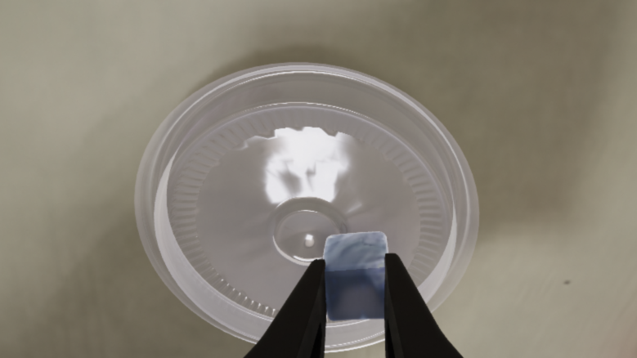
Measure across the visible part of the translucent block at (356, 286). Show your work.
Real size: about 2.3 cm
Edges: (354, 232), (358, 319)
Size in the image = sqrt((358 - 354)^2 + (319 - 232)^2) = 87 px
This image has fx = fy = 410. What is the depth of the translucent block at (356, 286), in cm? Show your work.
Depth = focal length * real size / size in the image = 410 * 2.3 / 87 = 10.8 cm
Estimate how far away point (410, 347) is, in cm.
6.6
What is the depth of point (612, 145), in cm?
12.2
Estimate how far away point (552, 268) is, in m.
0.14
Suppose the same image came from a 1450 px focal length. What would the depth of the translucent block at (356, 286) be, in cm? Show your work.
Depth = focal length * real size / size in the image = 1450 * 2.3 / 87 = 38.3 cm
